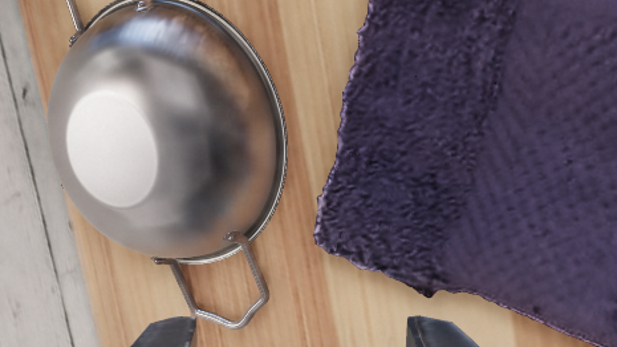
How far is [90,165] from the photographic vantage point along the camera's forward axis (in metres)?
0.28

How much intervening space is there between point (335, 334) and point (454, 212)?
0.07m

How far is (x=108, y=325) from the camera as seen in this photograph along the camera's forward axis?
13.27 inches

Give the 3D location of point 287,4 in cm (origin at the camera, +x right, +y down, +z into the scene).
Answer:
(-0.7, -5.2, 26.3)

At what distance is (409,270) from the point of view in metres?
0.26

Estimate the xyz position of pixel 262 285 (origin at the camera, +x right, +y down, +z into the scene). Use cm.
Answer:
(-1.6, 3.8, 29.0)

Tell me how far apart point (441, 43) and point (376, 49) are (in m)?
0.02

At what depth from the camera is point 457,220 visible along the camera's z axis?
0.24 m

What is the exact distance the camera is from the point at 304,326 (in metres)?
0.29

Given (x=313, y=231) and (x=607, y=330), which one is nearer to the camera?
(x=607, y=330)

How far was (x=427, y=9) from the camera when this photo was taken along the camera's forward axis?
0.23 metres

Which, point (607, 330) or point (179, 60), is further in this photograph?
point (179, 60)

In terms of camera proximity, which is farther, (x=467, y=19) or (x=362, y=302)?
(x=362, y=302)

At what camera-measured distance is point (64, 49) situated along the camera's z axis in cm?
31.0

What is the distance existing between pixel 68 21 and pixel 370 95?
0.13 meters

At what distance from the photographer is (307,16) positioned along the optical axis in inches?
10.25

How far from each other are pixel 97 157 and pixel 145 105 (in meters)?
0.03
